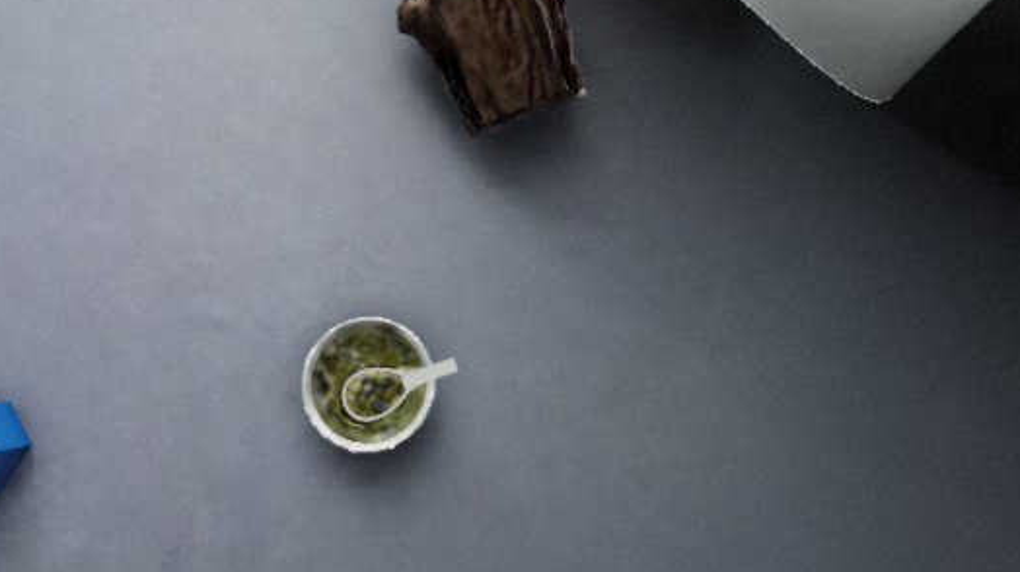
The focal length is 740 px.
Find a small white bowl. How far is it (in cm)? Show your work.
Location: (396, 378)
Edges: (331, 442), (405, 328)
Apparent size = √((405 − 331)² + (442 − 328)²) = 136 px
Physical size ≈ 4.3 cm
Depth = focal length × physical size ÷ apparent size = 740 × 4.3 ÷ 136 = 23.4 cm
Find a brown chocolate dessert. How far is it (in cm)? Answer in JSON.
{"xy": [464, 10], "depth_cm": 24.0}
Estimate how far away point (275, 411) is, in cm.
25.7
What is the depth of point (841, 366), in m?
0.275
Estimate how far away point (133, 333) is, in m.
0.258
